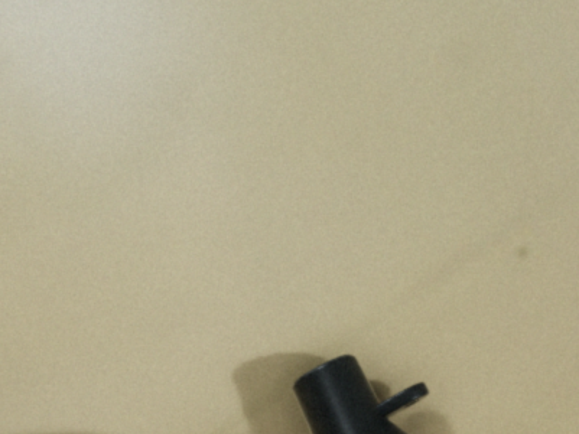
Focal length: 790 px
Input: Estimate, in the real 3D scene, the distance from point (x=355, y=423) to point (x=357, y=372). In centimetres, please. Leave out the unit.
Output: 1.3
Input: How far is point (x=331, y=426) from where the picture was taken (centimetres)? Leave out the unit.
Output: 19.8
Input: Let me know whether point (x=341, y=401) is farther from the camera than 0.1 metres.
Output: yes
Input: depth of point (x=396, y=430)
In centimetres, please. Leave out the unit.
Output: 19.8
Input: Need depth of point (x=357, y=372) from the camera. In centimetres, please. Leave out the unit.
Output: 20.4
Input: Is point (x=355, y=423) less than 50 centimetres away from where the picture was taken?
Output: yes
